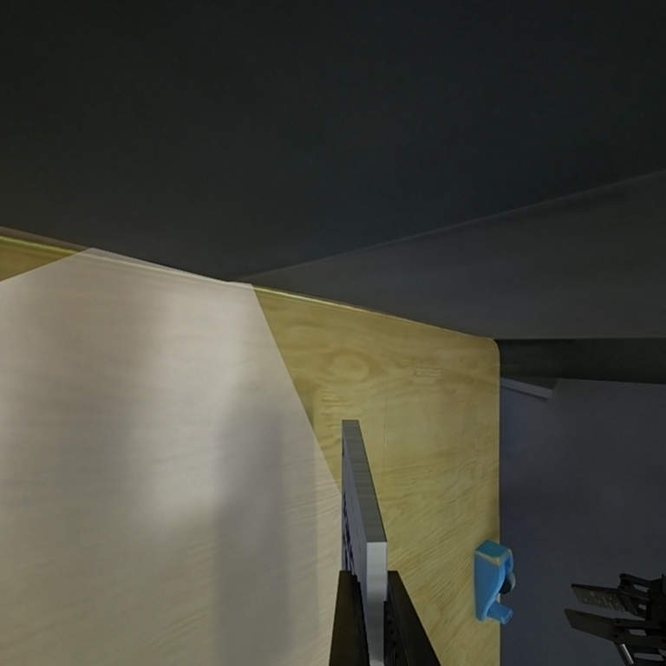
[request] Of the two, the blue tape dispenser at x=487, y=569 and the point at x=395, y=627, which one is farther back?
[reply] The blue tape dispenser at x=487, y=569 is further away.
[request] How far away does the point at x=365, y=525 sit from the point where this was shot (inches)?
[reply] Depth: 4.9in.
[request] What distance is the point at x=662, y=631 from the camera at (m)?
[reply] Its depth is about 0.385m.
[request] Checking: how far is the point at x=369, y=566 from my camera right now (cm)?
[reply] Around 11.6cm.
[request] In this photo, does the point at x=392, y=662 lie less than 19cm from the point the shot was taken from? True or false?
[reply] True.
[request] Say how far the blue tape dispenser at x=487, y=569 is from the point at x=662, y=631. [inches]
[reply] Best guess: 7.7in.
